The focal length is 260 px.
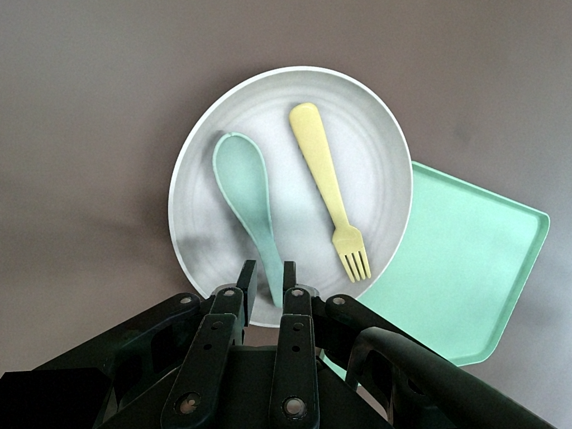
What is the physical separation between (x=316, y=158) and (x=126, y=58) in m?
0.136

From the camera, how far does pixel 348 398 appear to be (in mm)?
71

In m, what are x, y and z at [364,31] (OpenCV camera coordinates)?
(0.064, -0.150, 0.210)

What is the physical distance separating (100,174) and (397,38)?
0.258 m

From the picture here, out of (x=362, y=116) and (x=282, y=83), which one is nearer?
(x=282, y=83)

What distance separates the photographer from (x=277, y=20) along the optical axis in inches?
7.14

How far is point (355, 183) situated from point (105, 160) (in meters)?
0.188

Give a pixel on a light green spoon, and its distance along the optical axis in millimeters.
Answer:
(251,184), 194 millimeters

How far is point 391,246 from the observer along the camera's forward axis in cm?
23.8

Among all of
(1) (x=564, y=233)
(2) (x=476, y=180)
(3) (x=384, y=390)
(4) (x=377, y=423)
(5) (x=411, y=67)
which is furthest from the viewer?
(1) (x=564, y=233)

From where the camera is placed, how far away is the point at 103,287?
180mm

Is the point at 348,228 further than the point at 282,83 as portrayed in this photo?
Yes

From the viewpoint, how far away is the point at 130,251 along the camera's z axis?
0.181 meters

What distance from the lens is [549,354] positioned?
62.7 cm

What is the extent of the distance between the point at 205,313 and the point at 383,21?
257 mm

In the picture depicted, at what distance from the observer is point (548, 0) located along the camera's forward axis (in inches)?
11.52

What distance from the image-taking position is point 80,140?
0.154m

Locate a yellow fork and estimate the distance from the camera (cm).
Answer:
(322, 162), 19.9 cm

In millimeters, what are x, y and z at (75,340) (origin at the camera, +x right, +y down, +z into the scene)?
(-149, 89, 182)
